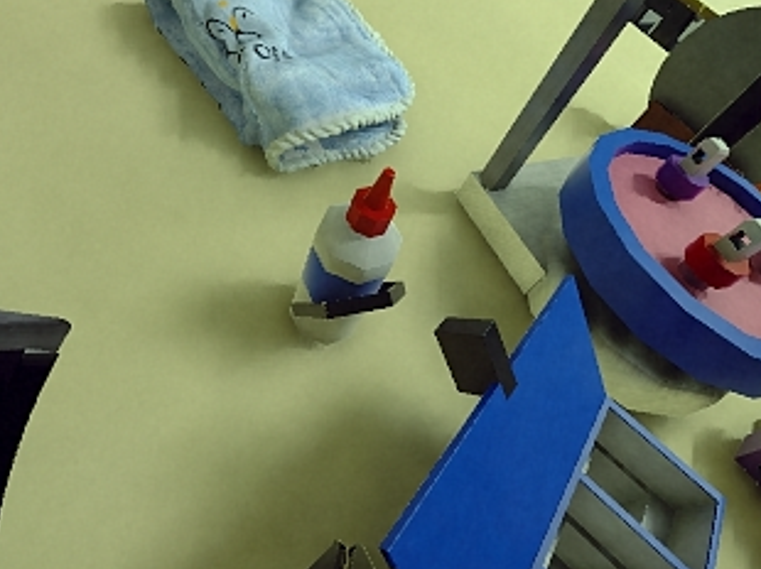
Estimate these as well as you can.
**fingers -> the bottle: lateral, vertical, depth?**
0 millimetres to the right / 66 millimetres up / 67 millimetres forward

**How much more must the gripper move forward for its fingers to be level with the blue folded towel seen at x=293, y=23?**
220 millimetres

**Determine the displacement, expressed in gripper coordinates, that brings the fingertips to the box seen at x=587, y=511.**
81 millimetres to the right / 30 millimetres down / 53 millimetres forward

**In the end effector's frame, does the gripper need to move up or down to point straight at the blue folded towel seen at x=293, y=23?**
up

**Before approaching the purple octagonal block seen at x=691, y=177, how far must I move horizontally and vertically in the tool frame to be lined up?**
171 millimetres to the right / 92 millimetres up

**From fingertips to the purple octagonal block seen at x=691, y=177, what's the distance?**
249 millimetres

